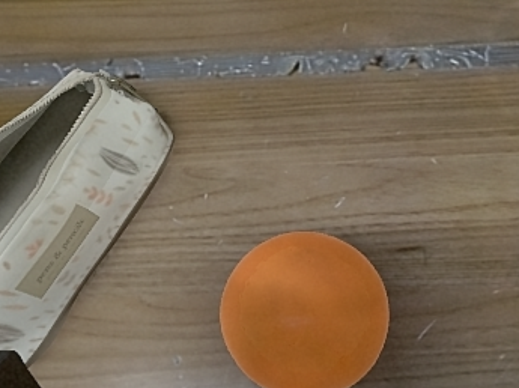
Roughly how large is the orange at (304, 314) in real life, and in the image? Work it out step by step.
Physical size ≈ 6.9 cm
Edges: (245, 255), (364, 374)
Size in pixels = √((364 - 245)² + (374 - 255)²) = 168 px
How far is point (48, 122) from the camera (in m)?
0.241
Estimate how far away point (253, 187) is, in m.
0.228
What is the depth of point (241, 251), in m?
0.217
